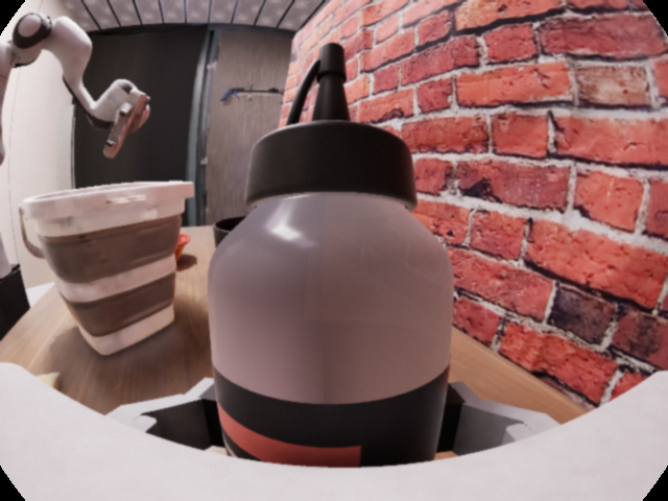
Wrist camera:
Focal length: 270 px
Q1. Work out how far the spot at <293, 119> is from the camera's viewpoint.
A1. about 6.7 cm

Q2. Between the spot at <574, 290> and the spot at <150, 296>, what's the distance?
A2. about 51.6 cm

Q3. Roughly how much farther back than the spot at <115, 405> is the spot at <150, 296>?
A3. about 11.2 cm

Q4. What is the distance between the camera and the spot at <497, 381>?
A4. about 26.7 cm

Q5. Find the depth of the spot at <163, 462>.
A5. about 2.6 cm

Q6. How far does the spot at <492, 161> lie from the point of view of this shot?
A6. about 33.6 cm

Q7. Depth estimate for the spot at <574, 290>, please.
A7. about 22.6 cm

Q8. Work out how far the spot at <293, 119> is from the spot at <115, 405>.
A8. about 30.6 cm

